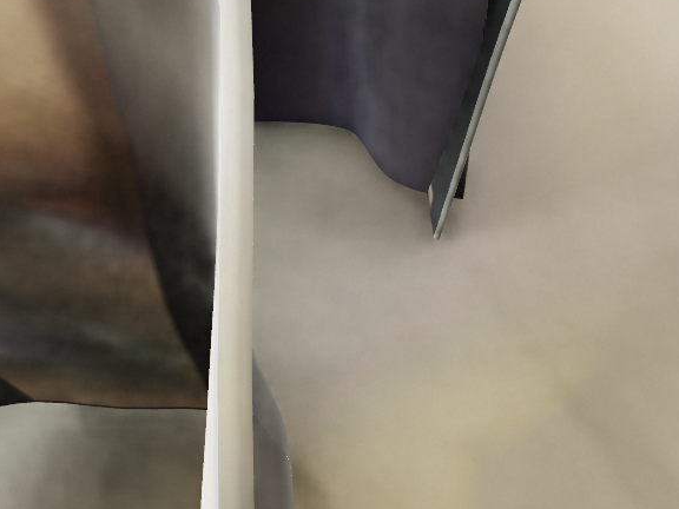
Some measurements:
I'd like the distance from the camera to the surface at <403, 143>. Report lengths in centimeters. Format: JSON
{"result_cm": 30.1}

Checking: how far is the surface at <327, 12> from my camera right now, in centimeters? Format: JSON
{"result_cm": 27.4}

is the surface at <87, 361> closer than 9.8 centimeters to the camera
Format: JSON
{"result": false}

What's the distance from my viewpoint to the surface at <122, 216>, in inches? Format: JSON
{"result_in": 5.9}

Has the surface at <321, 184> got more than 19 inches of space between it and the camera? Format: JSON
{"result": false}

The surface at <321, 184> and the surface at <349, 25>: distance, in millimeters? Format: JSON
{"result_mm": 81}

